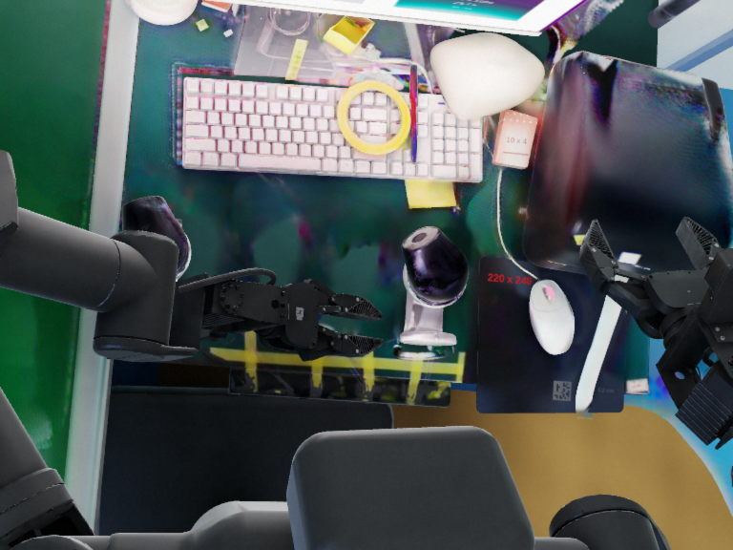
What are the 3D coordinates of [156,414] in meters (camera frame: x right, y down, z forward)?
(-0.383, 0.254, 1.662)

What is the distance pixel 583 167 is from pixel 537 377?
1.056 ft

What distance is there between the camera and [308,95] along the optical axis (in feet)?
4.144

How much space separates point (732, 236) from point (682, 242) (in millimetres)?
220

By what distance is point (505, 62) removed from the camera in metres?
1.297

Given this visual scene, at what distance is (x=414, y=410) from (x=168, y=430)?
1.964ft

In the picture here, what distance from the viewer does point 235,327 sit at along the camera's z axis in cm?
107.5

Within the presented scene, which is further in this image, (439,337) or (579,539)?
(439,337)

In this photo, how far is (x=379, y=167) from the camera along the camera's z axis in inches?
50.41

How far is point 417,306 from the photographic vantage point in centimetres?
125.8

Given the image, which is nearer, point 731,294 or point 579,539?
point 579,539

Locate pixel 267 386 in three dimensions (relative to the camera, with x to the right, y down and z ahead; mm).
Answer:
(-134, 151, 1244)

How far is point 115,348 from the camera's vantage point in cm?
89.9

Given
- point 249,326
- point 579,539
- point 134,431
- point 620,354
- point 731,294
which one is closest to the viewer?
point 579,539

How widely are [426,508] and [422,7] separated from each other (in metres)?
0.801

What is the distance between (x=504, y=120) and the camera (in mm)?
1326

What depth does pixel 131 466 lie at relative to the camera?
164.5cm
